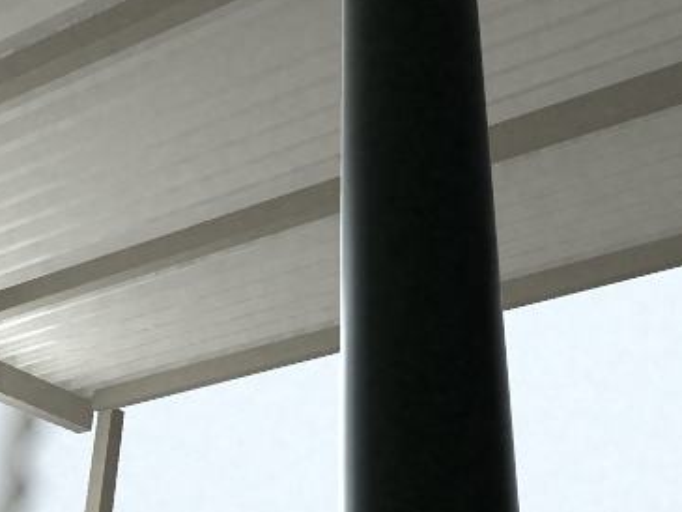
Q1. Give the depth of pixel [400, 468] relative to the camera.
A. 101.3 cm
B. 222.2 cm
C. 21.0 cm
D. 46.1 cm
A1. C. 21.0 cm

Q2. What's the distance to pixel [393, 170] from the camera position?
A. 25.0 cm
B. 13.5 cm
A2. A. 25.0 cm

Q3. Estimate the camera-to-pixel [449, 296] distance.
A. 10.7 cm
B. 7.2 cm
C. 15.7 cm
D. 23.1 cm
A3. D. 23.1 cm

